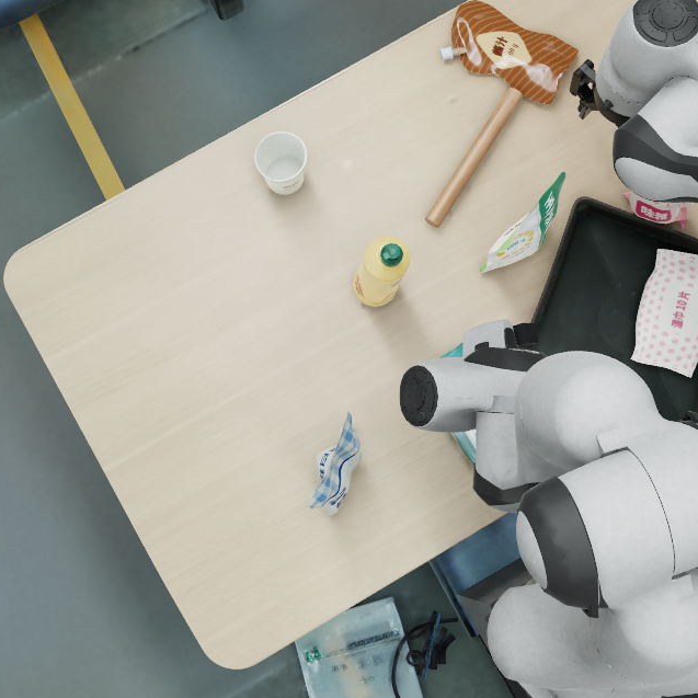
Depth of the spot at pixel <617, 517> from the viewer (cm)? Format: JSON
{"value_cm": 103}
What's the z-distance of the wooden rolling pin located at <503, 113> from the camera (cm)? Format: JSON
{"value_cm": 192}
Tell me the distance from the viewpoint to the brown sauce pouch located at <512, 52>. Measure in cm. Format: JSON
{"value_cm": 195}
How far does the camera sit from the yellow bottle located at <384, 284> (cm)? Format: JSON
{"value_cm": 175}
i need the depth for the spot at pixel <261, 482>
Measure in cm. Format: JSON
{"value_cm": 186}
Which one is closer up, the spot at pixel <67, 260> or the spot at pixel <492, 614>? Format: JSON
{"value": "spot at pixel <492, 614>"}
